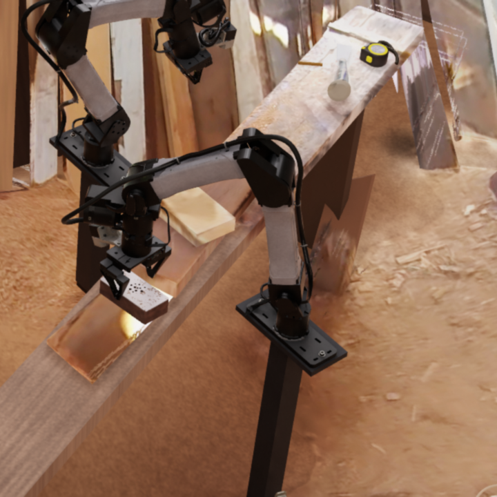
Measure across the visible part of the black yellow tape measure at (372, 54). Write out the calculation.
Physical span ≈ 8.6 cm
Endpoints: (359, 57), (396, 51)
Apparent span = √((396 − 359)² + (57 − 51)²) = 37 px
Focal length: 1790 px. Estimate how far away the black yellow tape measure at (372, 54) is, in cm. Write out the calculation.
Depth = focal length × physical span ÷ apparent span = 1790 × 8.6 ÷ 37 = 416.1 cm
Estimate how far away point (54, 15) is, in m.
3.511
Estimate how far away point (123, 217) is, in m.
3.320
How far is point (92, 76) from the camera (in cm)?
358.9
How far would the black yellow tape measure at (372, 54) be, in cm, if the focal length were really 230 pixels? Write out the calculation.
Depth = focal length × physical span ÷ apparent span = 230 × 8.6 ÷ 37 = 53.5 cm
